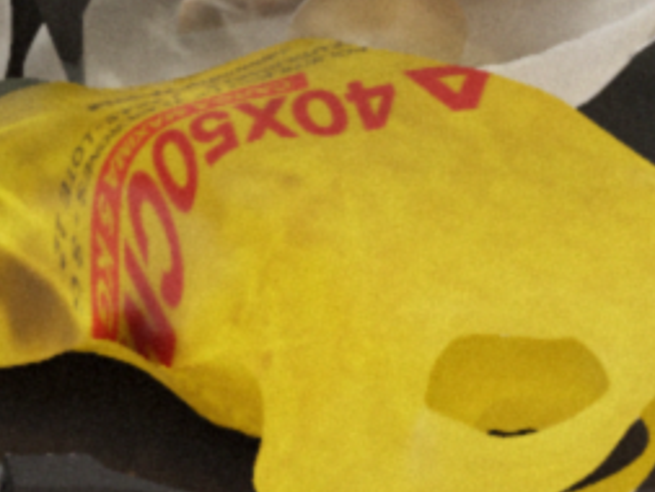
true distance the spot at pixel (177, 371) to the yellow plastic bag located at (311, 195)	0.08 meters
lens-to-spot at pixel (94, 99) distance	1.75 meters
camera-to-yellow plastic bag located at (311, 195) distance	1.67 meters
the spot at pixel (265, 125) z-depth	1.70 meters
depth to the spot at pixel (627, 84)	1.85 meters
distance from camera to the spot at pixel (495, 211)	1.67 meters
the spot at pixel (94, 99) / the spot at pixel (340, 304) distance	0.17 meters
